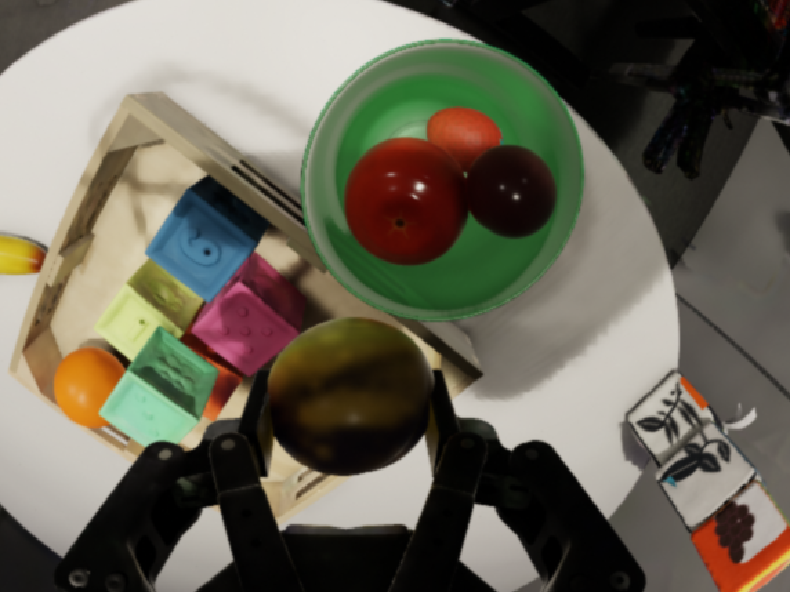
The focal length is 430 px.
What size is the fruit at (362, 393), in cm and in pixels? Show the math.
Real span ≈ 5.6 cm
Opposite edges: (270, 409), (434, 382)
Span in the image = √((434 - 270)² + (409 - 382)²) = 166 px
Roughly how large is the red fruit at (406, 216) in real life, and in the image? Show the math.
Real span ≈ 7.4 cm
Opposite edges: (406, 136), (406, 266)
Span in the image = 266 - 136 = 130 px
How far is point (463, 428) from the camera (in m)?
0.131
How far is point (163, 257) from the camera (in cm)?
25.5
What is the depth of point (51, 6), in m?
0.771
